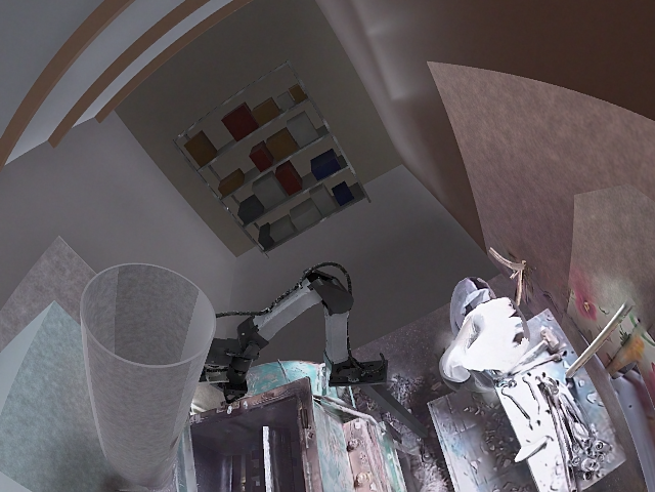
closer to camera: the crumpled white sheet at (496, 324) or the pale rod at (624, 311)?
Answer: The pale rod.
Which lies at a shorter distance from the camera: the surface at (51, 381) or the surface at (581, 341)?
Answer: The surface at (51, 381).
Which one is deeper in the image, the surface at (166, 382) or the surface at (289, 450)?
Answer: The surface at (289, 450).
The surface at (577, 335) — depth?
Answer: 106.3 centimetres.
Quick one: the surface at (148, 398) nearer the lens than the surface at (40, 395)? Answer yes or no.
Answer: Yes.
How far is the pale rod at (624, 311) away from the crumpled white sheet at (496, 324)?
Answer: 55.9 centimetres.
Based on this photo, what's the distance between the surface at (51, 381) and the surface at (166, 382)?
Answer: 50.7 centimetres.
